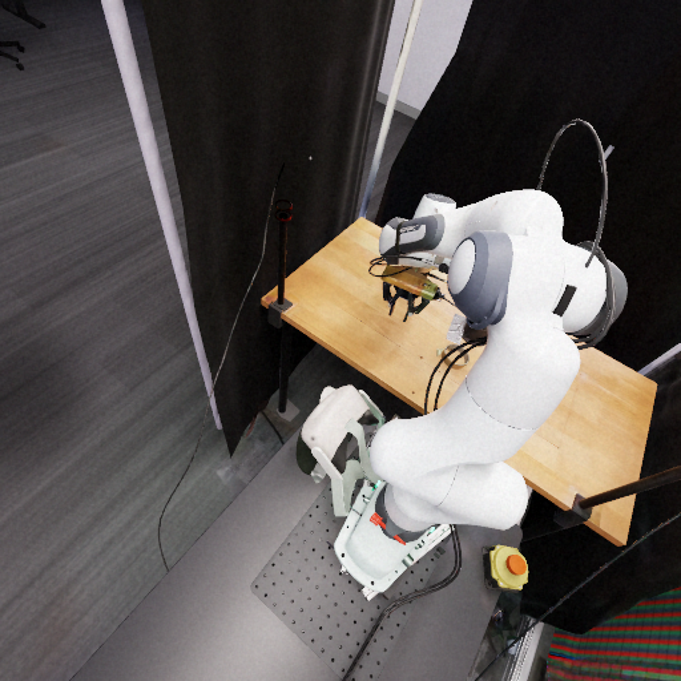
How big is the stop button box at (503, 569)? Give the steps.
Physical span: about 9.9 cm
Opposite edges: (484, 569), (528, 569)
Span in pixels = 528 - 484 = 44 px
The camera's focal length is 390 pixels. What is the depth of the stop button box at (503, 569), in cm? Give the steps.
Depth = focal length * physical span / span in pixels = 390 * 9.9 / 44 = 87.8 cm
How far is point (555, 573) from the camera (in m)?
1.419
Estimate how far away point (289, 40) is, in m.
0.812
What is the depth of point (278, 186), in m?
1.062
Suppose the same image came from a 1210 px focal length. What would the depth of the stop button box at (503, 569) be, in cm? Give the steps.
Depth = focal length * physical span / span in pixels = 1210 * 9.9 / 44 = 272.2 cm
